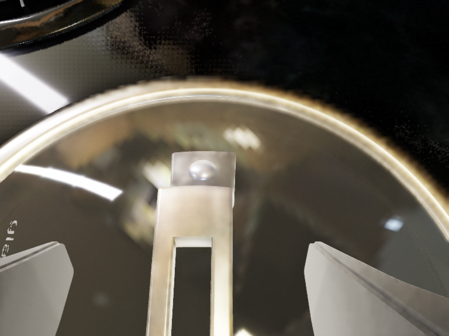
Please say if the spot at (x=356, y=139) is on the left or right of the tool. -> Right for the spot at (x=356, y=139).
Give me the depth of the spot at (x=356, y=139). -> It's roughly 0.154 m from the lens.
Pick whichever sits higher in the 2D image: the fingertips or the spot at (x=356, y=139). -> In the 2D image, the spot at (x=356, y=139) appears higher than the fingertips.
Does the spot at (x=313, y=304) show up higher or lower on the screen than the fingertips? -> The spot at (x=313, y=304) is lower in the photo.
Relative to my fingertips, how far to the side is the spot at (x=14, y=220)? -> 0.053 m left.
